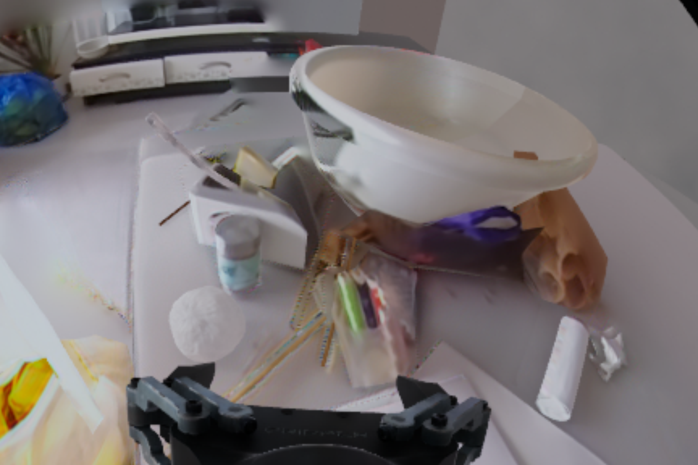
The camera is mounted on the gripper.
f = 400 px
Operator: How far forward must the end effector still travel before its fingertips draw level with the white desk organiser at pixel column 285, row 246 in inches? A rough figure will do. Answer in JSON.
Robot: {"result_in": 8}
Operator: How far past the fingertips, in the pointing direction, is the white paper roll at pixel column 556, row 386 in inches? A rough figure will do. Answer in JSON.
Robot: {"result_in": 4}
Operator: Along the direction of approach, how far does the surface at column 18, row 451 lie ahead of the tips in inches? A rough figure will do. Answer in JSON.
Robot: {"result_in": 3}
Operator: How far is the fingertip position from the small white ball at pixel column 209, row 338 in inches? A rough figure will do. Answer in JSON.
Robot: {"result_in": 5}
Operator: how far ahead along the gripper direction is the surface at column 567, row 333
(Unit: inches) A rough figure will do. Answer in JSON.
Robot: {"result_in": 6}
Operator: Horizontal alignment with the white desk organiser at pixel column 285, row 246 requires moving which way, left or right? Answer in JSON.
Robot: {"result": "left"}
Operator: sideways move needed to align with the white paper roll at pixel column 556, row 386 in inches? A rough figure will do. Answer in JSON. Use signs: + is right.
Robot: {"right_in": 10}
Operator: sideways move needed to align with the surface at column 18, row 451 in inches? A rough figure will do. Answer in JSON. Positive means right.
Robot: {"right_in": -12}
